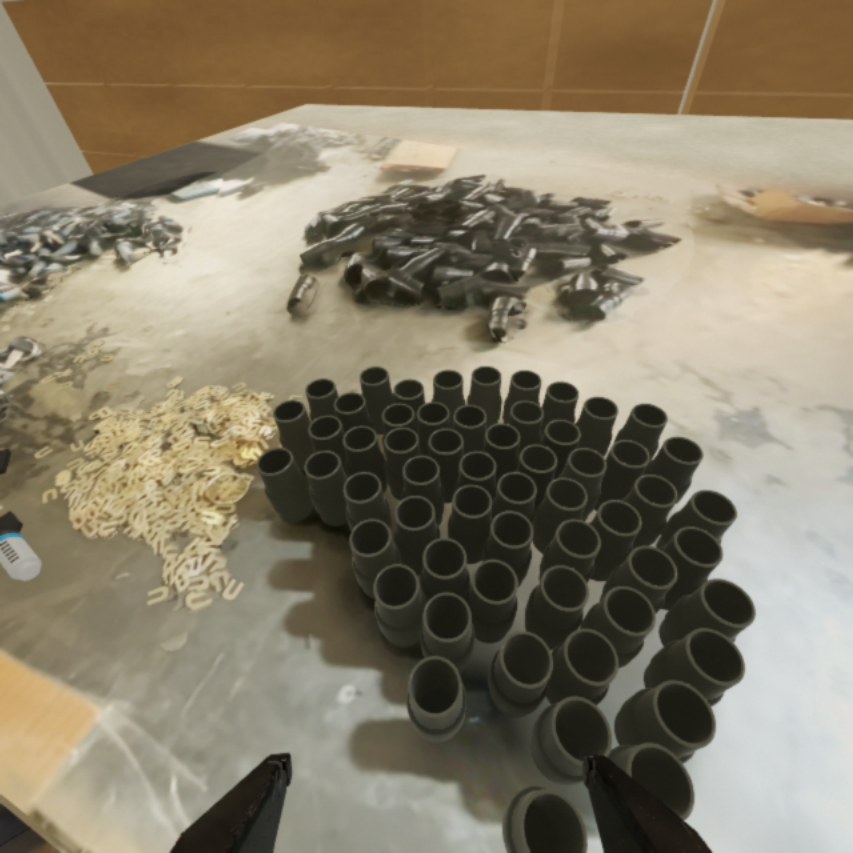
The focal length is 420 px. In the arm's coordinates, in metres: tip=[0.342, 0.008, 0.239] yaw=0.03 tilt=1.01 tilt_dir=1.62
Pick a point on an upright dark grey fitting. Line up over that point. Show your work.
Upright dark grey fitting: at (453, 629)
Where the gripper would land: (444, 805)
Gap right in the picture ≈ 0.008 m
Gap up in the picture ≈ 0.067 m
Picture right, in the arm's axes = (cos(yaw), sin(yaw)) = (cos(0.03), sin(0.03)) = (1.000, 0.030)
Picture up, in the arm's axes = (-sin(yaw), cos(yaw)) = (-0.030, 1.000)
Move = gap right * picture right + gap up * picture up = 0.008 * (1.000, 0.030) + 0.067 * (-0.030, 1.000) = (0.006, 0.067) m
New position = tip + move = (0.342, 0.008) + (0.006, 0.067) = (0.348, 0.075) m
Distance to move = sqrt(0.006^2 + 0.067^2) = 0.067 m
Lined up before the move (within 0.02 m)? 0.067 >= 0.02, so no
